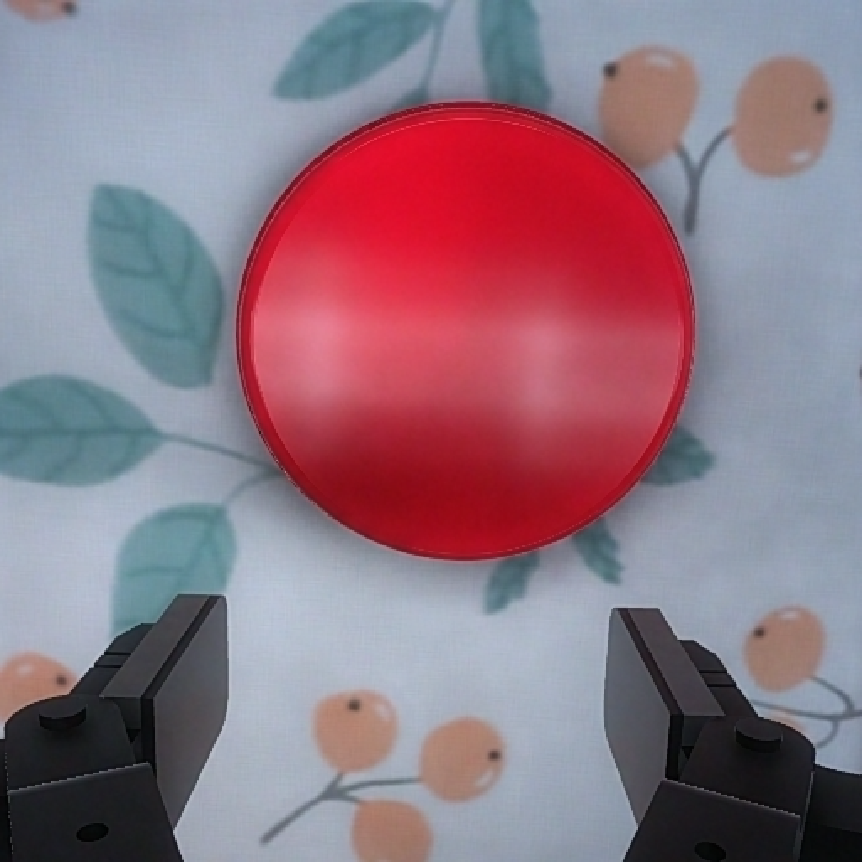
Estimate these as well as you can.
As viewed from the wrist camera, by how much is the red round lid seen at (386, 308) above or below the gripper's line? up 52 mm
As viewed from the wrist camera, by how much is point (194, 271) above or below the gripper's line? up 59 mm
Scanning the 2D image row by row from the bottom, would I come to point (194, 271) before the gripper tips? no
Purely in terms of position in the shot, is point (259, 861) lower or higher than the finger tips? lower
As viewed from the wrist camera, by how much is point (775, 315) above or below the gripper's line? up 50 mm
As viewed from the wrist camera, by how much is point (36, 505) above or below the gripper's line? up 6 mm
